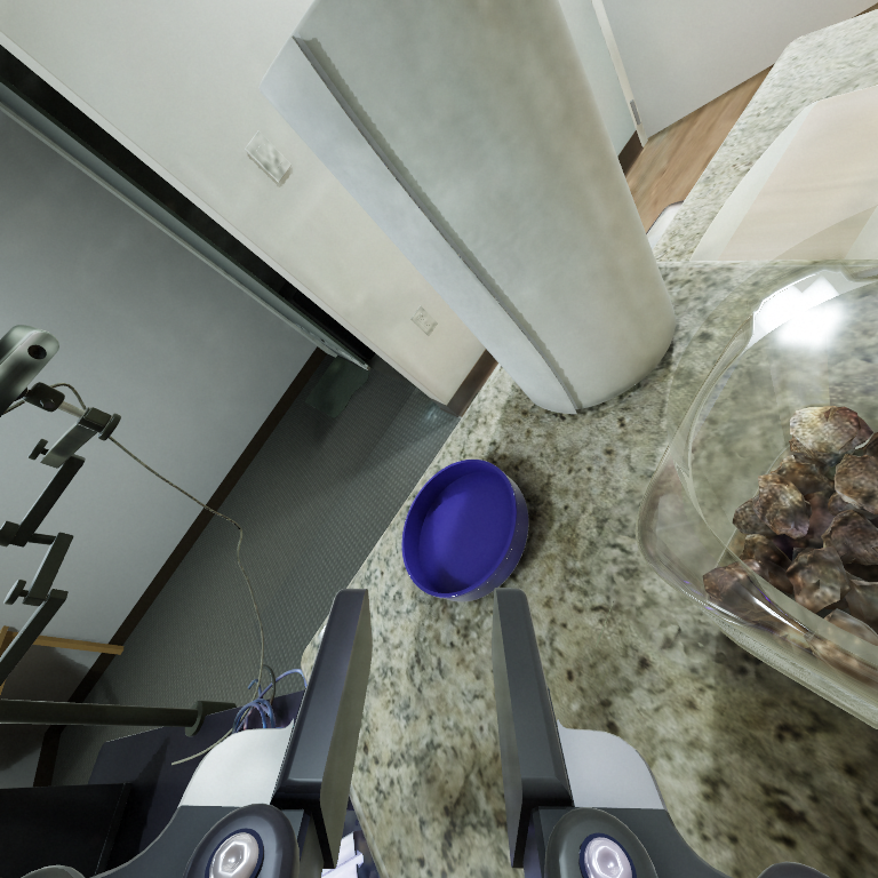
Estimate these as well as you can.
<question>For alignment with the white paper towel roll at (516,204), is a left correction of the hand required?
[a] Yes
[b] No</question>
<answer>b</answer>
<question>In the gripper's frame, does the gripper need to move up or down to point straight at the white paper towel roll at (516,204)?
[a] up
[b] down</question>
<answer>a</answer>
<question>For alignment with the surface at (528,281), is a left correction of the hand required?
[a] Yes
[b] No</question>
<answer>b</answer>
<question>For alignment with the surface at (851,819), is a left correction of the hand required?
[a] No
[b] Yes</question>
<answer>a</answer>
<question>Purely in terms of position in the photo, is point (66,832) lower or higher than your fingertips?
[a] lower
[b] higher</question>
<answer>a</answer>
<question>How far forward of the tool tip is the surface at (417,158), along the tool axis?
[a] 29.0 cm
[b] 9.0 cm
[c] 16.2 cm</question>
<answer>c</answer>
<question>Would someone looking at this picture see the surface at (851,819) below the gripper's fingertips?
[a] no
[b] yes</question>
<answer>b</answer>
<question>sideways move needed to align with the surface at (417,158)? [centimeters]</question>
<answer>0.9 cm left</answer>
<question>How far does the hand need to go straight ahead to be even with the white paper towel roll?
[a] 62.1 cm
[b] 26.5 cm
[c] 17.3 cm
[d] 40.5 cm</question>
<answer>c</answer>
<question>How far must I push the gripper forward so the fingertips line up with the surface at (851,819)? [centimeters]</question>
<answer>2.0 cm</answer>
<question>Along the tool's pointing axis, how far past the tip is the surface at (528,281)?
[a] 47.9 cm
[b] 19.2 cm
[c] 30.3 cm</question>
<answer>b</answer>
